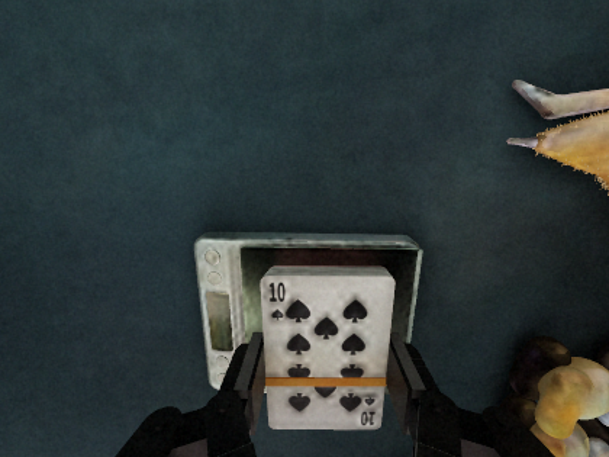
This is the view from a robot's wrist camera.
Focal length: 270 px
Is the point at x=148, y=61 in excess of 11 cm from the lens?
yep
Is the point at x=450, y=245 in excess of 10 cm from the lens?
yep
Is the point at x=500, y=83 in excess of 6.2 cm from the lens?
yep
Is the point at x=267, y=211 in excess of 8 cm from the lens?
yep
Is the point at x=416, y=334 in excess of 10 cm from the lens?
yep
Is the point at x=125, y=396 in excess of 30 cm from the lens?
nope
